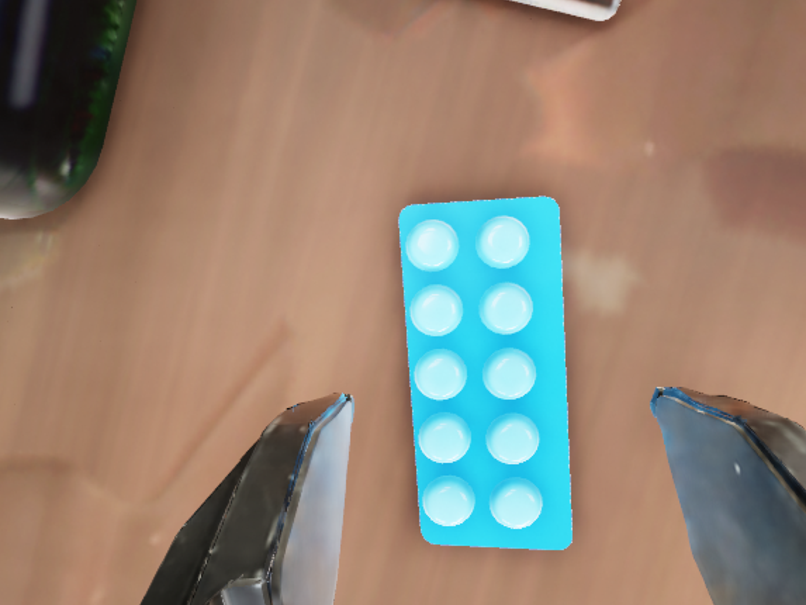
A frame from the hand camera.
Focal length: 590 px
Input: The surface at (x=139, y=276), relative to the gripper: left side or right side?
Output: left
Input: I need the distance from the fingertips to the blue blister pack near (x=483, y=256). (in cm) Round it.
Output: 5 cm
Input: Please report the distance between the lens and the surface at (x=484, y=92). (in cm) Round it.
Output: 15 cm
